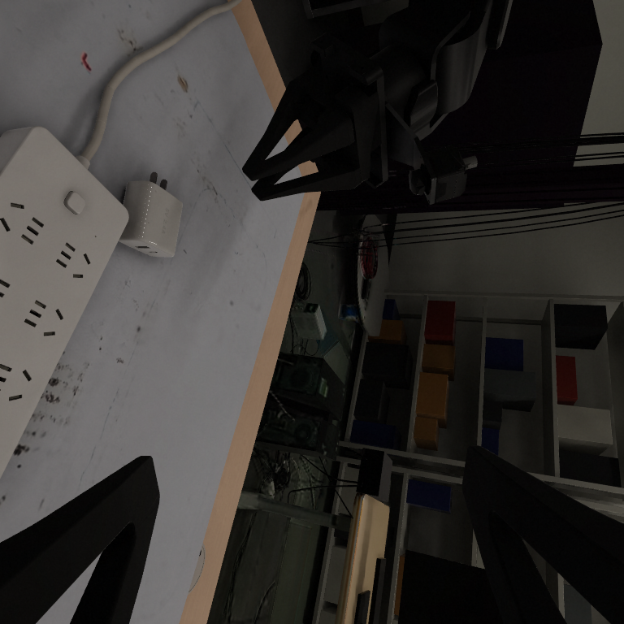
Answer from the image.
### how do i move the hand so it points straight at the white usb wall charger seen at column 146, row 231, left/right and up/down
12.6 cm left and 0.9 cm up.

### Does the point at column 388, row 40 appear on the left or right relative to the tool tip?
Right.

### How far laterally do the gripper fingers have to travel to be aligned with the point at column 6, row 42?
18.3 cm left.

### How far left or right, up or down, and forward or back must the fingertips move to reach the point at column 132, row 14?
14.1 cm left, 17.3 cm up and 33.7 cm forward.

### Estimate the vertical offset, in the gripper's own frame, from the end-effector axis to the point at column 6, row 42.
13.2 cm up.

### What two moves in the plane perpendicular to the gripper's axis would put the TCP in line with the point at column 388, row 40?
6.4 cm right and 14.5 cm up.

